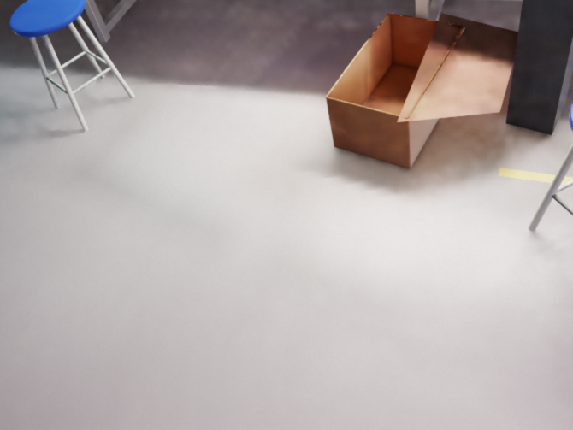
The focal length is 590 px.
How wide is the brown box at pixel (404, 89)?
Approximately 0.49 meters
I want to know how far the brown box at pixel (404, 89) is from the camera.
Approximately 2.13 meters
